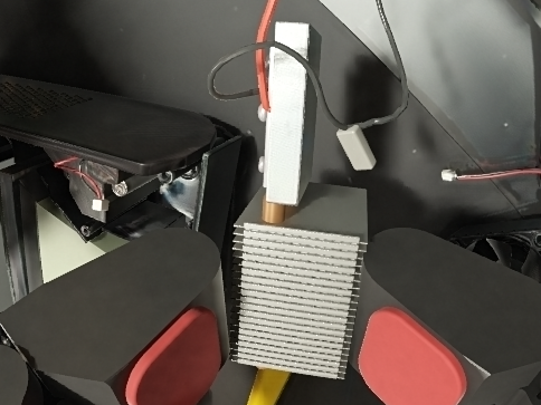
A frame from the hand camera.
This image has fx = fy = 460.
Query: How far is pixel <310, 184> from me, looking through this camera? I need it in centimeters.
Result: 15.2 centimeters from the camera.
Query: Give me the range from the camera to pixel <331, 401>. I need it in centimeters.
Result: 24.9 centimeters from the camera.
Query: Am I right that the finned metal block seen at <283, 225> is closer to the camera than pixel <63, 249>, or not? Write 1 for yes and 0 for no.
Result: 1
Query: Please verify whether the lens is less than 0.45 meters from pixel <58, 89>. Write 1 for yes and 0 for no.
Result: 1
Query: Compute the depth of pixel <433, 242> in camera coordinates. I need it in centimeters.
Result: Approximately 11.6 centimeters.
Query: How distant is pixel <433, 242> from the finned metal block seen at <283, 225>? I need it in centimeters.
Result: The distance is about 3.9 centimeters.
